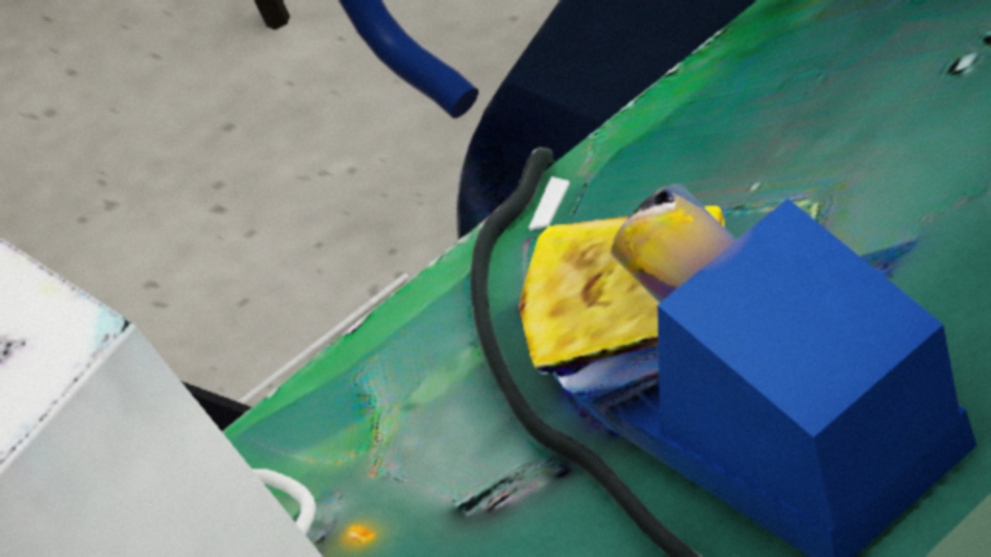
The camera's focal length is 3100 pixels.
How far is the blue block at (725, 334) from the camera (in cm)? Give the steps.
Real size ≈ 11.9 cm
Opposite edges: (613, 243), (922, 494)
Apparent size = √((922 - 613)² + (494 - 243)²) = 398 px
Depth = focal length · real size / apparent size = 3100 · 11.9 / 398 = 92.7 cm
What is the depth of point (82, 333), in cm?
68.7
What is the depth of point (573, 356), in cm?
97.7
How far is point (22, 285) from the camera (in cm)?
70.5
